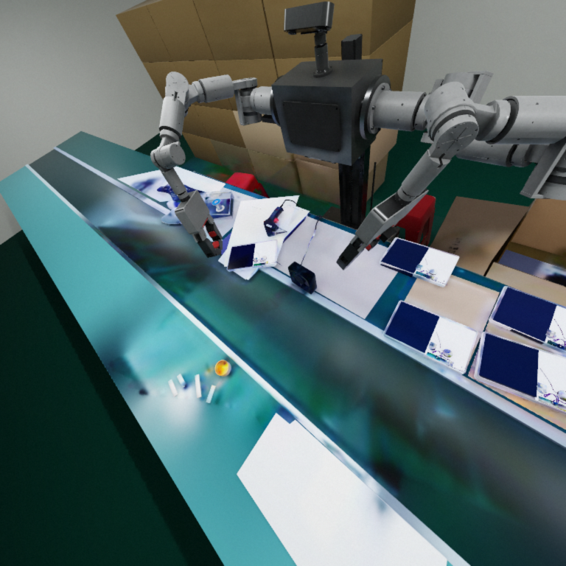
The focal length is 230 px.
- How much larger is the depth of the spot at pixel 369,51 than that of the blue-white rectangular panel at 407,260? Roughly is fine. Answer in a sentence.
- It's 29 cm farther away.
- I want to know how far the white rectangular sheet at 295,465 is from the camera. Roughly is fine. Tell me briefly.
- 70 cm, roughly.
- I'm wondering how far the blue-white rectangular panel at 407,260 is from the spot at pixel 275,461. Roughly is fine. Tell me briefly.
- roughly 86 cm
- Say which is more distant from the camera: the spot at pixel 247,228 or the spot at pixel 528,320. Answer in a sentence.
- The spot at pixel 247,228, it's more distant.
